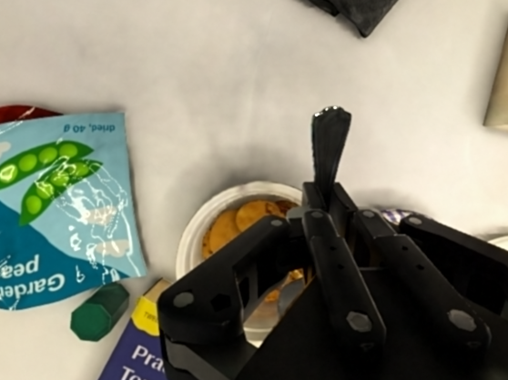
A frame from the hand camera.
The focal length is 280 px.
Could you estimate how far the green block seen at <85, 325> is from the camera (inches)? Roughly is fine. The z-distance from the camera to the green block seen at <85, 325> is 11 in.
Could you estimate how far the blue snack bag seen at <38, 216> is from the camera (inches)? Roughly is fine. The z-distance from the camera to the blue snack bag seen at <38, 216> is 10 in.
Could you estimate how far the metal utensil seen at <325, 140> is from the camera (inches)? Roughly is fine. The z-distance from the camera to the metal utensil seen at <325, 140> is 6 in.
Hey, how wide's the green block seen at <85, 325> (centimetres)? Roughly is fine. The width of the green block seen at <85, 325> is 4 cm.
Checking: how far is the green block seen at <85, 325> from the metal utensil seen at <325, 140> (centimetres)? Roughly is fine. The green block seen at <85, 325> and the metal utensil seen at <325, 140> are 30 cm apart.
